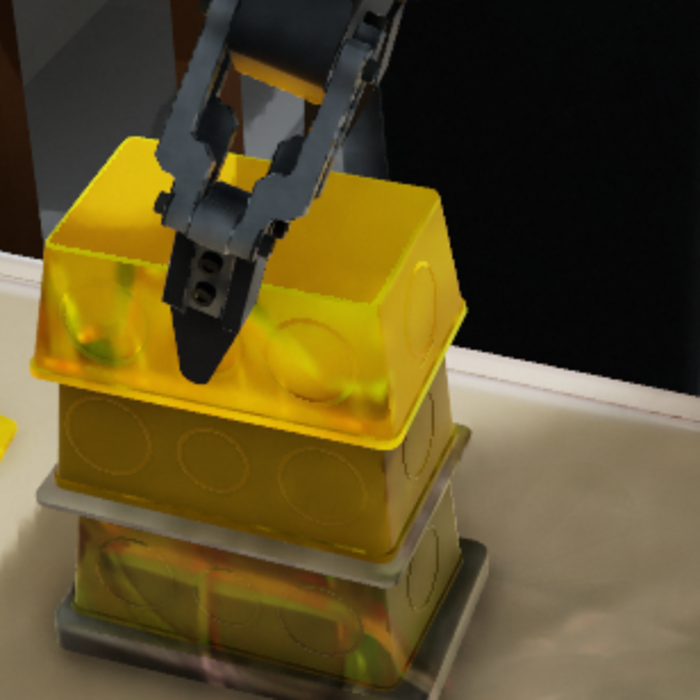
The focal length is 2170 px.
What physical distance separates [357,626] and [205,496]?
0.183 ft

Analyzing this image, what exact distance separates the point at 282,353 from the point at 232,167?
64 mm

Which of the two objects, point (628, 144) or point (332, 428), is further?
point (628, 144)

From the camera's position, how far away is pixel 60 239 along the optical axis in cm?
56.8

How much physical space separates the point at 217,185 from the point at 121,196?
0.09 metres

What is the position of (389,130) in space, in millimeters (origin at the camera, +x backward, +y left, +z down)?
(-991, -18, -100)

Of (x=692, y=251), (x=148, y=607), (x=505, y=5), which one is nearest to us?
(x=148, y=607)

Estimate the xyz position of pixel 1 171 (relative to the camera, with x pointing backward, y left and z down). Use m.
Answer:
(-2.179, 0.347, -0.177)

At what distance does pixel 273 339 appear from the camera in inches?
21.93

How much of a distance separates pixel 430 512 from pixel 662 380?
0.46 m

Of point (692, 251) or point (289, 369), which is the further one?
point (692, 251)

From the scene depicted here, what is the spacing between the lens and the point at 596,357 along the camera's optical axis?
1051mm

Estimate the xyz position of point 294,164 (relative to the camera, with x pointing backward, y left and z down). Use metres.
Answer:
(-0.497, 0.013, -0.042)

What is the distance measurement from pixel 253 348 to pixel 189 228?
79 mm

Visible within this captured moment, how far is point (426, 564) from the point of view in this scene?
62.5 centimetres

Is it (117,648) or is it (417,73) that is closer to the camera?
(117,648)

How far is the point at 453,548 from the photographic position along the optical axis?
647 millimetres

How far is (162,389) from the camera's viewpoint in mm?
577

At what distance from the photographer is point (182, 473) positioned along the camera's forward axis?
59.5 cm

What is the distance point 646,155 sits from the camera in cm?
94.6

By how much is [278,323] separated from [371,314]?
0.03 meters

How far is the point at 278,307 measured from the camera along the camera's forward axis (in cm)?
55.2

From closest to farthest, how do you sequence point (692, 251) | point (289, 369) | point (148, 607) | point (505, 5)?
point (289, 369) → point (148, 607) → point (505, 5) → point (692, 251)
